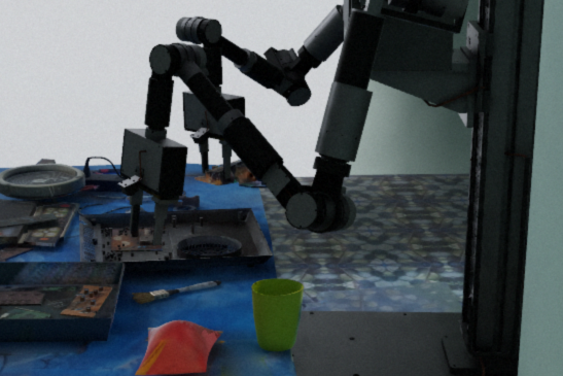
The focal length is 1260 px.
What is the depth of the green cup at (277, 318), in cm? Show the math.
Physical size ≈ 12.1 cm
Endpoints: (277, 278), (277, 351)
Size in the image = 351 - 278 = 73 px
Depth = focal length × physical size / size in the image = 1260 × 12.1 / 73 = 208.8 cm
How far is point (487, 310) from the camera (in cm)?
248.1
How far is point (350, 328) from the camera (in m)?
2.74
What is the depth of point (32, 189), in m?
2.75
